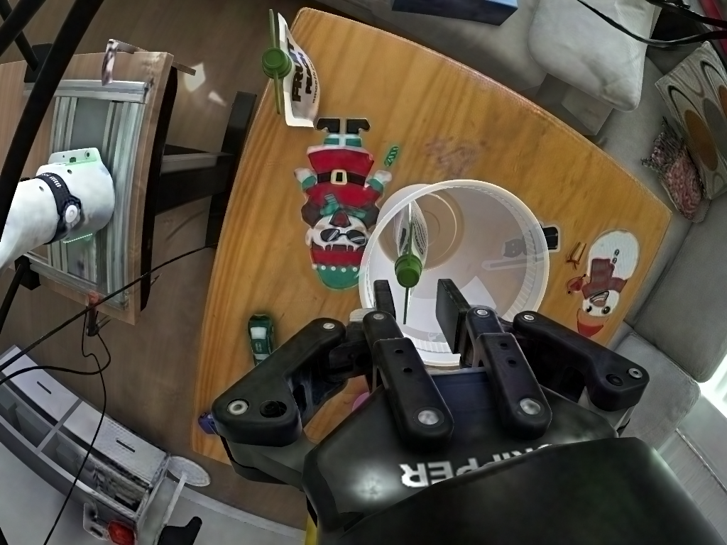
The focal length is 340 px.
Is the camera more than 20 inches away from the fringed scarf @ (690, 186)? yes
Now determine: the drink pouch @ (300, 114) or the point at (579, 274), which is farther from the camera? The point at (579, 274), by depth.
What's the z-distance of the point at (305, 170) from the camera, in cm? 29.7 centimetres from the camera.
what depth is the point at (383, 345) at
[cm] About 9.7 centimetres.
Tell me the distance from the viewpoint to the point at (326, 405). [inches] Looks like 15.5 inches.
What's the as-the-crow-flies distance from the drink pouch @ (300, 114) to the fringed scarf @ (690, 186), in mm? It comes to 1314 millimetres.
